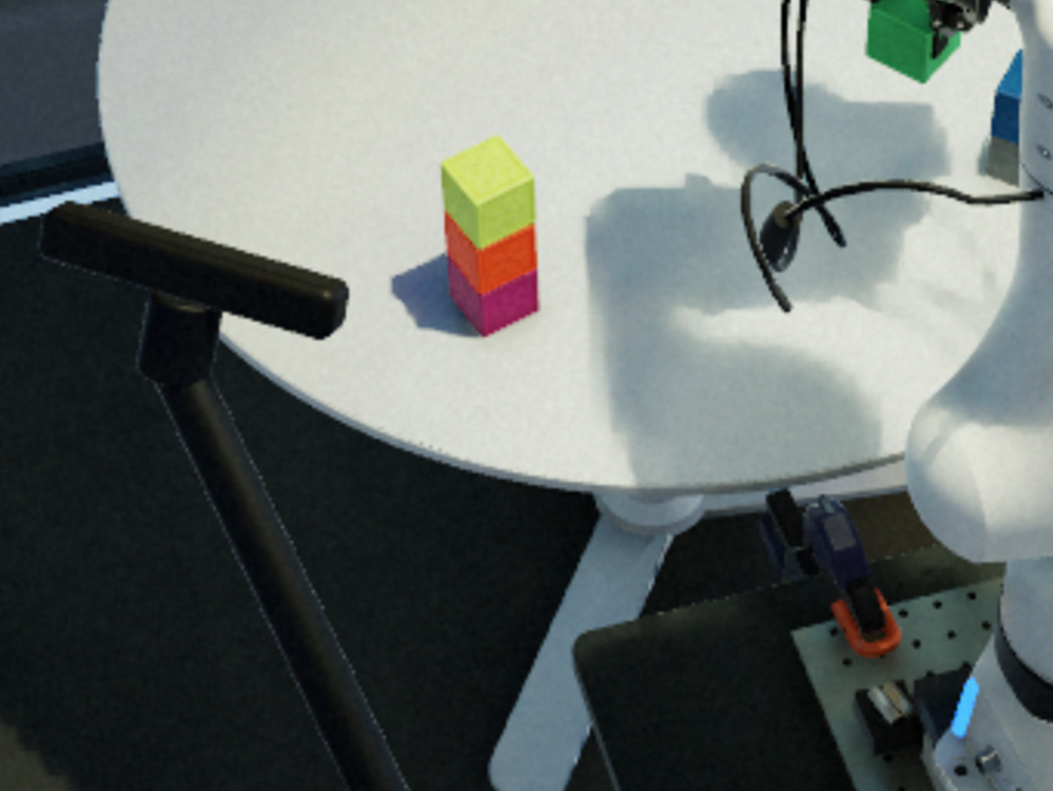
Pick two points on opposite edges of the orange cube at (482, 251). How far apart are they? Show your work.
Actual span ≈ 7.1 cm
Endpoints: (447, 251), (537, 251)
Span in the image = 537 − 447 = 90 px
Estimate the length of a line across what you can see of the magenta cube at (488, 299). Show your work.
Actual span ≈ 7.1 cm
Endpoints: (451, 294), (539, 307)
Span in the image = √((539 − 451)² + (307 − 294)²) = 89 px
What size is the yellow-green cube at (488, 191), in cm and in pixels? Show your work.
Actual span ≈ 7.4 cm
Endpoints: (467, 148), (510, 234)
Span in the image = √((510 − 467)² + (234 − 148)²) = 96 px
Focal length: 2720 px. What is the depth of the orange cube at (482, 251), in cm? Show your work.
Depth = focal length × actual span / span in the image = 2720 × 7.1 / 90 = 214.6 cm
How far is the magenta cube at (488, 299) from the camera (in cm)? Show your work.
Depth = focal length × actual span / span in the image = 2720 × 7.1 / 89 = 217.0 cm
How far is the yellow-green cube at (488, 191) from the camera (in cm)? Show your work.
Depth = focal length × actual span / span in the image = 2720 × 7.4 / 96 = 209.7 cm
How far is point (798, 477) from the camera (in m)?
2.06
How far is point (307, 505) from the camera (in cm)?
293.9
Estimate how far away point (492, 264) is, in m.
2.11
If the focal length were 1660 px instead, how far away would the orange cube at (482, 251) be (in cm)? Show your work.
Depth = focal length × actual span / span in the image = 1660 × 7.1 / 90 = 131.0 cm
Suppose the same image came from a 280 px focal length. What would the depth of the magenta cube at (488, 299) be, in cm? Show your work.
Depth = focal length × actual span / span in the image = 280 × 7.1 / 89 = 22.3 cm
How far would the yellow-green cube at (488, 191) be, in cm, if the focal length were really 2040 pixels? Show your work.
Depth = focal length × actual span / span in the image = 2040 × 7.4 / 96 = 157.2 cm
